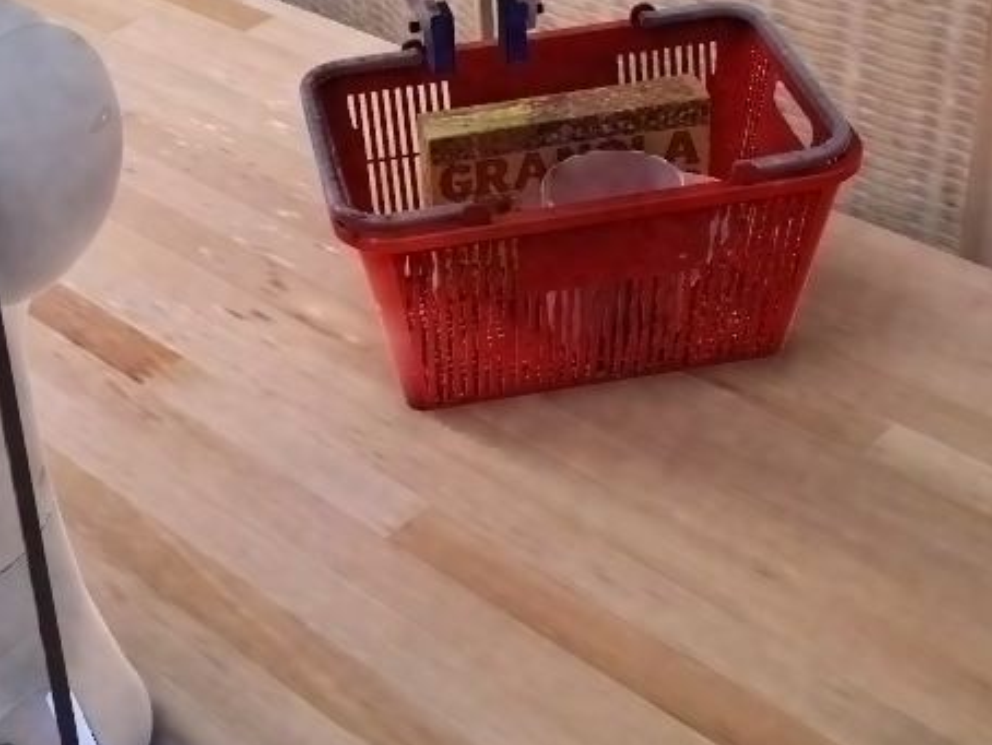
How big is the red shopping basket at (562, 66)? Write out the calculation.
True span ≈ 27.3 cm
Edges: (338, 238), (862, 154)
Apparent span = √((862 − 338)² + (238 − 154)²) = 531 px
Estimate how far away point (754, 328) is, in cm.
100.3
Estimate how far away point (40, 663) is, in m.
0.726
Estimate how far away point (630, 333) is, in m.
0.990
